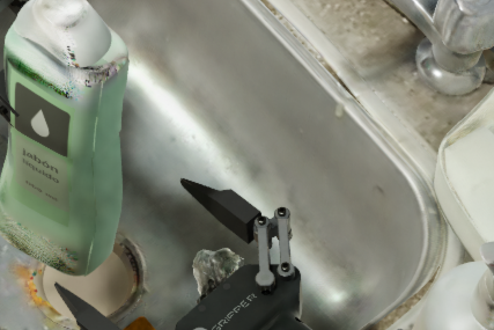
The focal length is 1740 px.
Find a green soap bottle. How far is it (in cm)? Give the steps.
Location: (80, 211)
Opposite edges: (8, 146), (120, 153)
Apparent span = √((120 − 8)² + (153 − 146)²) = 112 px
True span ≈ 6.6 cm
Depth = focal length × true span ÷ apparent span = 1740 × 6.6 ÷ 112 = 102.5 cm
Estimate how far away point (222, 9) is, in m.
1.332
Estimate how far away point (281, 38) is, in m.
1.290
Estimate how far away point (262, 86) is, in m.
1.340
